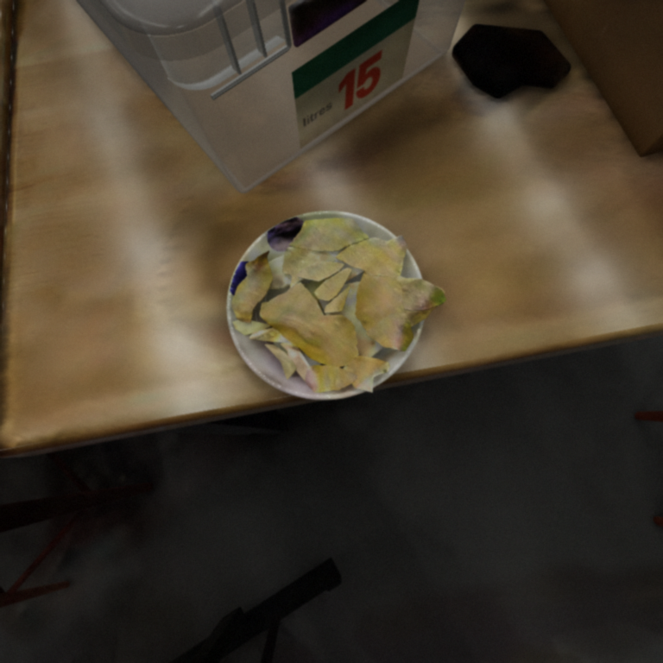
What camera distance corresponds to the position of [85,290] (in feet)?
1.035

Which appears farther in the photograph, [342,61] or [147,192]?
[147,192]

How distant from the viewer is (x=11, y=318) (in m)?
0.312

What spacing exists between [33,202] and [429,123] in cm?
34.6

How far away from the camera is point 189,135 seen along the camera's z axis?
34.9cm

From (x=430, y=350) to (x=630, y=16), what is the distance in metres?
0.286

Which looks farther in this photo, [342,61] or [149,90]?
[149,90]

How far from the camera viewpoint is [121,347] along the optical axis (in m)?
0.301

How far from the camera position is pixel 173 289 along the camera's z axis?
311 mm

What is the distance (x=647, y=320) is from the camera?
284mm

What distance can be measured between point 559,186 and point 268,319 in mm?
253

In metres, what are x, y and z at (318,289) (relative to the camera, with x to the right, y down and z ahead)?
(-0.009, -0.029, 0.275)

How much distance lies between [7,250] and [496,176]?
1.336 feet

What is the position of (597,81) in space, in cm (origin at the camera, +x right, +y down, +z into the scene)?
(22.5, -21.1, 33.4)

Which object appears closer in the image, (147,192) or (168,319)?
(168,319)

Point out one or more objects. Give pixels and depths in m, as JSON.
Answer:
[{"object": "pale yellow flake", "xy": [325, 231], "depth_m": 0.284}]

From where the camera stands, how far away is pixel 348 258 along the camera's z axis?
0.276m

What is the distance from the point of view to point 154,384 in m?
0.292
